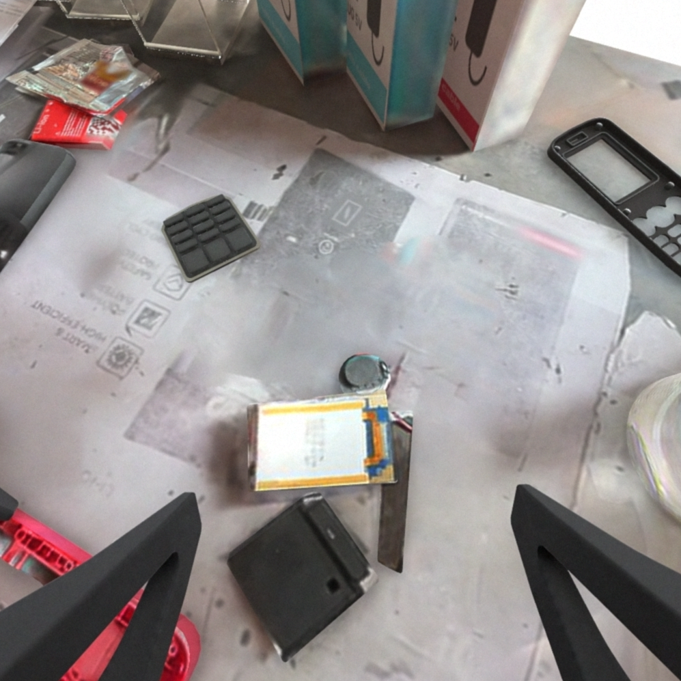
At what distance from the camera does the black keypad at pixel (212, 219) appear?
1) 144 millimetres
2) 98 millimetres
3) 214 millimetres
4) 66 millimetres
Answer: 3
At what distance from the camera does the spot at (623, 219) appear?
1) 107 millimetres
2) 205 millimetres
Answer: 2
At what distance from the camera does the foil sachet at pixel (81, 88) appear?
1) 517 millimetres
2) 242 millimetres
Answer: 2
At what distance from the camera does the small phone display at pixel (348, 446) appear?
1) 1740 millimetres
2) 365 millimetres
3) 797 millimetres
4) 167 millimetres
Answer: 4
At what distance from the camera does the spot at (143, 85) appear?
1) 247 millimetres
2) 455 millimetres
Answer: 1
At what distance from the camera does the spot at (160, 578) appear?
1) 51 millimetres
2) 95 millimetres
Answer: 2
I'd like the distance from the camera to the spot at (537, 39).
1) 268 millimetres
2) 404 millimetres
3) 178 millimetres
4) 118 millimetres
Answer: 3
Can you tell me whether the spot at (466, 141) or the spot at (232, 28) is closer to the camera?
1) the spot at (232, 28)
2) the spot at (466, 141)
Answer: 2
